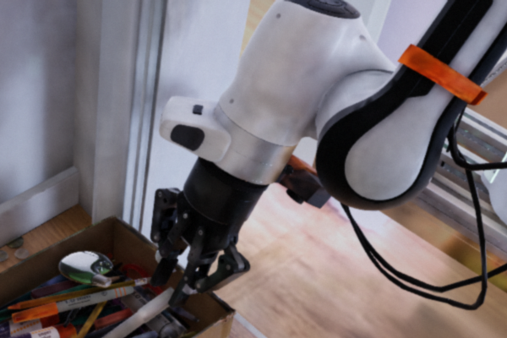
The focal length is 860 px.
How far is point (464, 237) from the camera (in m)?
1.224
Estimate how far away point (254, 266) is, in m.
2.109
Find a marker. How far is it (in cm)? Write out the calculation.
Pixel: (120, 292)
Endpoints: (57, 307), (133, 288)
Span in the image = √((133 − 57)² + (307 − 288)²) = 78 px
Physical span ≈ 8.7 cm
Distance from the camera = focal length × physical span / span in the image = 860 × 8.7 / 78 = 95.9 cm
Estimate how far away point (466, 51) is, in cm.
67.1
